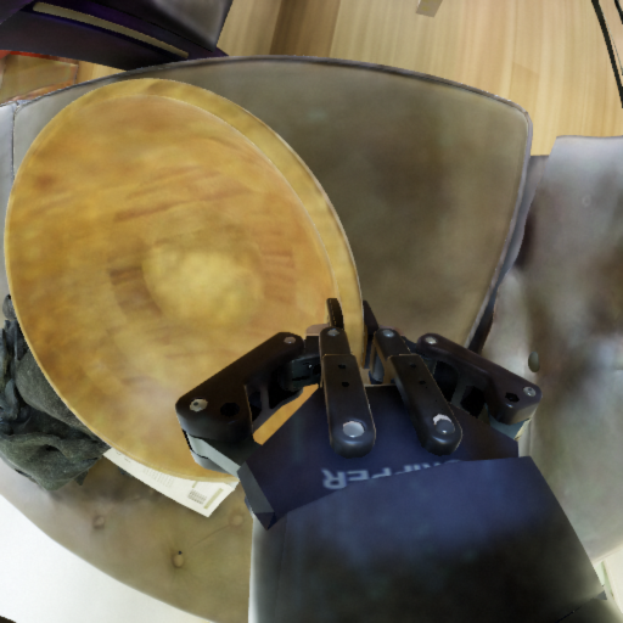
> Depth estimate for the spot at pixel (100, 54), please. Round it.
Depth: 19 cm.
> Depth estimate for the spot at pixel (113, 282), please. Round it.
Depth: 25 cm.
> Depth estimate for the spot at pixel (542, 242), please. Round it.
Depth: 23 cm.
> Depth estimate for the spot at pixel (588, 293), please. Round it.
Depth: 18 cm.
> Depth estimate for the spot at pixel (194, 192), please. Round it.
Depth: 22 cm.
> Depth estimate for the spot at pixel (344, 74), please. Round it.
Depth: 23 cm.
